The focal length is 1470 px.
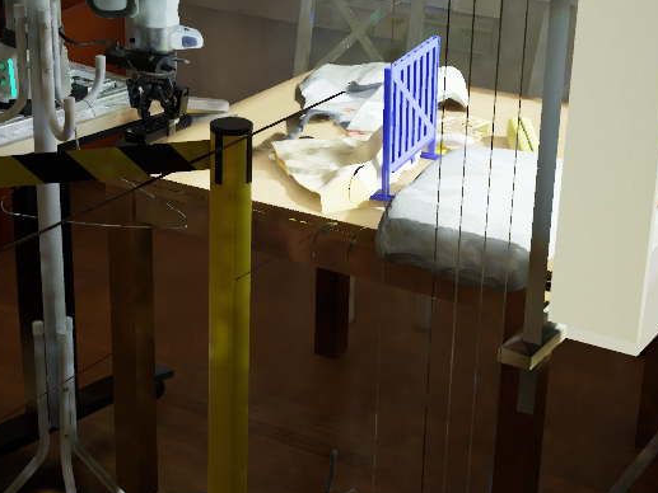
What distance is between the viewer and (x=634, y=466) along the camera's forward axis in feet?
9.65

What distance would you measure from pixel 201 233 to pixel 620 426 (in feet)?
4.02

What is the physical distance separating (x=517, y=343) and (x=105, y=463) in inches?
50.89

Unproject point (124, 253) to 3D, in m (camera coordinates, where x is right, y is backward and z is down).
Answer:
(-0.400, -2.864, 0.014)

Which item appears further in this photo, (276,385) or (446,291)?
(276,385)

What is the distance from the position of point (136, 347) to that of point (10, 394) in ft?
2.30

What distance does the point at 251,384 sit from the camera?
3585mm

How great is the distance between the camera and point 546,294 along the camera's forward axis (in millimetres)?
2436

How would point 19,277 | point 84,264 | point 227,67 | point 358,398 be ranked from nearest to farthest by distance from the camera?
point 19,277 → point 358,398 → point 84,264 → point 227,67

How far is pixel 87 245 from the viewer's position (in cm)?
436.6

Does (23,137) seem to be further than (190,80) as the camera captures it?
No

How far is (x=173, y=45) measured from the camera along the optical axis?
2.83m

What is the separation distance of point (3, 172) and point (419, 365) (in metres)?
1.79

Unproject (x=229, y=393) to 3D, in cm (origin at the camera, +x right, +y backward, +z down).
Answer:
(-15.7, -232.9, 23.3)

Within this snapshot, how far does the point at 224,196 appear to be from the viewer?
220.6cm

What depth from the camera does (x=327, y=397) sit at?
3.54 metres

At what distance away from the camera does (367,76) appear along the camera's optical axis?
10.566 ft
